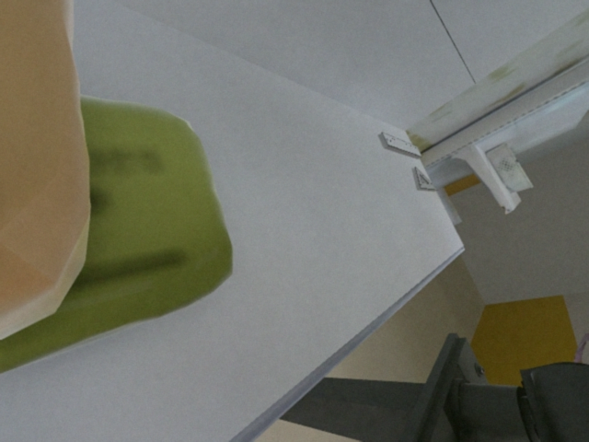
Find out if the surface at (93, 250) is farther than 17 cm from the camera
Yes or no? no
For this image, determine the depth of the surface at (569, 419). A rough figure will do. Somewhere near 19 cm.
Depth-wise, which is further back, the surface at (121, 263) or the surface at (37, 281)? The surface at (121, 263) sits farther back.
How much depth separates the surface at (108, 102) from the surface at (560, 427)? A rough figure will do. My estimate is 8 cm.
